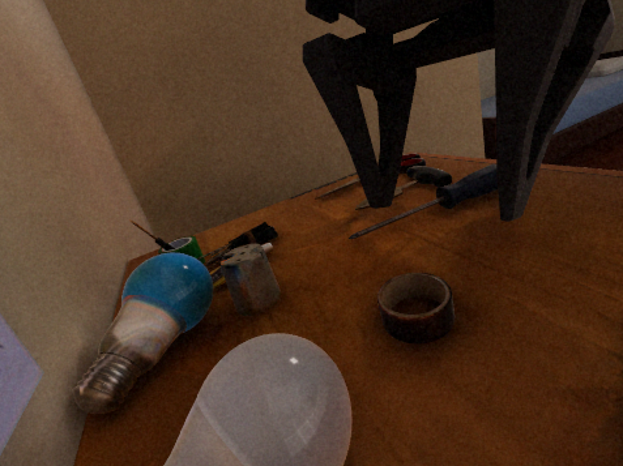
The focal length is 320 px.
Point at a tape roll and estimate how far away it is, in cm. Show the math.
Location: (421, 323)
Endpoints: (379, 308), (454, 308)
Apparent size = 454 - 379 = 75 px
True size ≈ 4.1 cm
Depth = focal length * true size / apparent size = 320 * 4.1 / 75 = 17.5 cm
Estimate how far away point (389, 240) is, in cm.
28.9
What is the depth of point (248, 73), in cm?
69.8
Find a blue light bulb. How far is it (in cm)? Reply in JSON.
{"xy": [170, 283], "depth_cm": 20.9}
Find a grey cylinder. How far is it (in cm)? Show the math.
Location: (254, 286)
Endpoints: (239, 246), (262, 313)
Apparent size = sqrt((262 - 239)^2 + (313 - 246)^2) = 71 px
True size ≈ 5.2 cm
Depth = focal length * true size / apparent size = 320 * 5.2 / 71 = 23.4 cm
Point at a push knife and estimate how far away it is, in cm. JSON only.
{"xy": [432, 178], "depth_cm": 38.1}
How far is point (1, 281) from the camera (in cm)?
15.9
